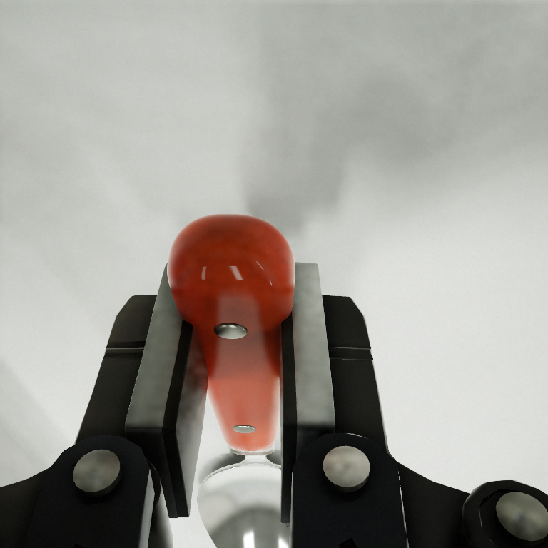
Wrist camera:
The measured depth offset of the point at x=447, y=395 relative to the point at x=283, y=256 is four inches.
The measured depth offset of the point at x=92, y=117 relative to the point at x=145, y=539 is two inches.
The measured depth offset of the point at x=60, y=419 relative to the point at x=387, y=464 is five inches.
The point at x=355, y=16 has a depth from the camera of four inches.
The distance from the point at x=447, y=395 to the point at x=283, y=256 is four inches.
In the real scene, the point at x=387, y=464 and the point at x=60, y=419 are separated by six inches, point to point.
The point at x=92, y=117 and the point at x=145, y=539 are three inches apart.
